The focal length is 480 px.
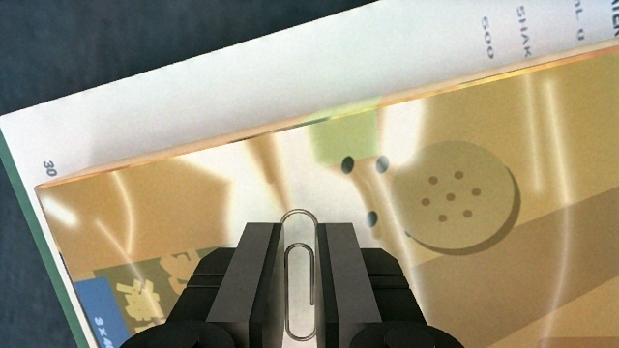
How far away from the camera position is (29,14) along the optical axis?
0.509 feet

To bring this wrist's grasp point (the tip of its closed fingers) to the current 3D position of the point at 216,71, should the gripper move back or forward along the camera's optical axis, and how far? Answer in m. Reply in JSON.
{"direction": "forward", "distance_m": 0.034}

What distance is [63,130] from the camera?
137 mm

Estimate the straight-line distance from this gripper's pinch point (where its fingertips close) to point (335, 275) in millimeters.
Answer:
21

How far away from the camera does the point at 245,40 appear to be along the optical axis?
0.460 feet

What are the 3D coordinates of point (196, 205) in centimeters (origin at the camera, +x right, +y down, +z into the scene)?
(-2.6, 0.7, 11.0)

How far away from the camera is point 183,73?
0.124 m

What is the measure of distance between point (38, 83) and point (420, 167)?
0.135 metres

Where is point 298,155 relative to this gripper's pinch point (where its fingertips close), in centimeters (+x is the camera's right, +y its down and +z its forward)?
(0.0, -2.5, 1.4)

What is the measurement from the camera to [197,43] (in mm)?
144

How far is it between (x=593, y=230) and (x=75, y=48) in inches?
6.04

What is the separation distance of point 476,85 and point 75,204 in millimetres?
97

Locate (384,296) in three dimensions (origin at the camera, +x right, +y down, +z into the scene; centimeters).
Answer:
(1.1, 1.8, 6.9)

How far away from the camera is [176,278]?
11.7 centimetres

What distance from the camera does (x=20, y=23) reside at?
0.157 m

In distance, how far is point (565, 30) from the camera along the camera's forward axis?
3.94 inches

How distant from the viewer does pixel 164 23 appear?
0.475ft

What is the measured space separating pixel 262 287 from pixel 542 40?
8.1cm

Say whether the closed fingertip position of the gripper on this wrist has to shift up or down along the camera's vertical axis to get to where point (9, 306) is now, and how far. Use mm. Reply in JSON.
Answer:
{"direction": "down", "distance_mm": 34}

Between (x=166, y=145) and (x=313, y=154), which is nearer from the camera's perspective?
(x=313, y=154)

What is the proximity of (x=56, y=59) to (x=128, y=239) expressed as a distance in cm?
7.8

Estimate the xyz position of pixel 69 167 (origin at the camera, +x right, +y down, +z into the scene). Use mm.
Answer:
(-71, -2, 140)

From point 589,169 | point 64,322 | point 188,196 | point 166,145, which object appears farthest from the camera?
point 64,322

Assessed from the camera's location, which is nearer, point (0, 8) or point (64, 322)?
point (0, 8)

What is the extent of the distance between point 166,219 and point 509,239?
0.249 feet

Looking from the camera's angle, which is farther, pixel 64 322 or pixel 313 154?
pixel 64 322

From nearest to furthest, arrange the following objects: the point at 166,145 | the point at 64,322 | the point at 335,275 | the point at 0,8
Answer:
the point at 335,275 < the point at 166,145 < the point at 0,8 < the point at 64,322
